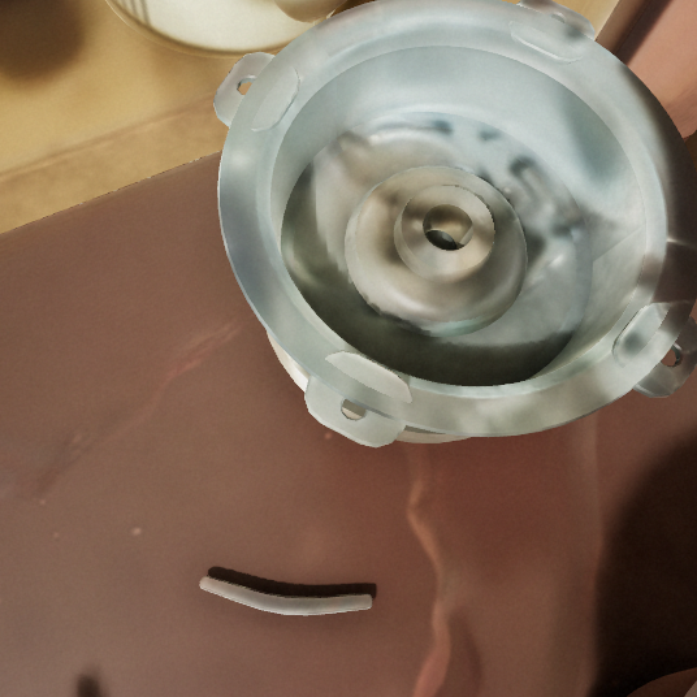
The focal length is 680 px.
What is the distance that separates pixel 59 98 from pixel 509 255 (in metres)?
0.207

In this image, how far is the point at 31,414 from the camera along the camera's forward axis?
0.180 m

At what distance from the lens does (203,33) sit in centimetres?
27.5

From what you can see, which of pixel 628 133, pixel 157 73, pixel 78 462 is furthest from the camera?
pixel 157 73

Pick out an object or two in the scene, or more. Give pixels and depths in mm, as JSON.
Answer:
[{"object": "grey motor housing cover", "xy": [407, 280], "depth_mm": 157}, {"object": "thin grey rod", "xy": [251, 598], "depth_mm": 166}]

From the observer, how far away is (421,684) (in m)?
0.170

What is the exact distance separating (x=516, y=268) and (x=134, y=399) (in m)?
0.106

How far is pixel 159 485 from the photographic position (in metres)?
0.178

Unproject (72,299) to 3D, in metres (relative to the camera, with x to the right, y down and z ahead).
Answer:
(-0.079, -0.014, 0.192)

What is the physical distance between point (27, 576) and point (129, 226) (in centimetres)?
10.1

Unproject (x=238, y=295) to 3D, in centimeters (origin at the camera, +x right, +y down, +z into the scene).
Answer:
(-3.2, -1.6, 20.0)

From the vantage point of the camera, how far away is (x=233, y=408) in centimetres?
18.8

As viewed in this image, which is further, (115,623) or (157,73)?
(157,73)

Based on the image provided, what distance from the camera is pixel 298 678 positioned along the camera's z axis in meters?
0.166

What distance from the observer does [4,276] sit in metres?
0.192

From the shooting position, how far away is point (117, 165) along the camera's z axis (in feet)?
0.870

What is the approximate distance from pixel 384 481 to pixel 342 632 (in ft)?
0.131

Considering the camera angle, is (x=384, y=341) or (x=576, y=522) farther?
(x=576, y=522)
